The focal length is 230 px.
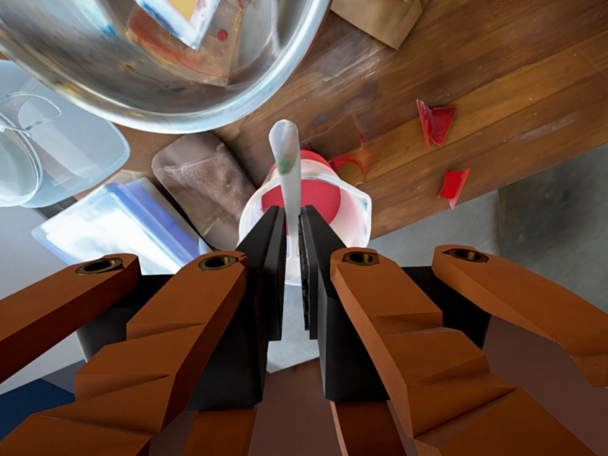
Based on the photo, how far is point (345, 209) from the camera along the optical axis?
25.2 cm

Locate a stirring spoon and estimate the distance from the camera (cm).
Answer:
(288, 141), 6.7 cm

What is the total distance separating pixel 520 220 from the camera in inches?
43.59

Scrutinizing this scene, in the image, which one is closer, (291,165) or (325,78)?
(291,165)

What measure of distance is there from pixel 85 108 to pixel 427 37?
32.0 cm

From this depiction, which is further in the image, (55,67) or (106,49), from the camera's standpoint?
(106,49)

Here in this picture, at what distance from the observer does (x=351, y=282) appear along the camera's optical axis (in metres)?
0.032

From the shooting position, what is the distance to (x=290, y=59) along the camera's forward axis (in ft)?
0.519

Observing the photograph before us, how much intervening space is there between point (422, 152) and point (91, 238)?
418 mm

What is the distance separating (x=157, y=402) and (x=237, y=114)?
0.190m

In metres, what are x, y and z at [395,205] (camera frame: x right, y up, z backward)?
(0.134, 0.034, -0.335)

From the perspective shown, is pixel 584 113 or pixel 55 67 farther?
pixel 584 113

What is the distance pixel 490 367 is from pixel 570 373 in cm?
15.1

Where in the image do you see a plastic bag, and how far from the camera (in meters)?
[202, 62], 0.232 meters

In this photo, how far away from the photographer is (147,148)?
28.0cm

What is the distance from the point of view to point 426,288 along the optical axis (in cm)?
3.9

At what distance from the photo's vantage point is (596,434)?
0.459 metres

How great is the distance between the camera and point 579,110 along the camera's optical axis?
0.282 m

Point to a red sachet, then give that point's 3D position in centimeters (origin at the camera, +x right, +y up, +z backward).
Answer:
[439, 117], at (16.0, 13.0, -27.0)

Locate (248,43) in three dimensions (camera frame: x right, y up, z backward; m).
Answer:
(-0.057, 0.188, -0.232)
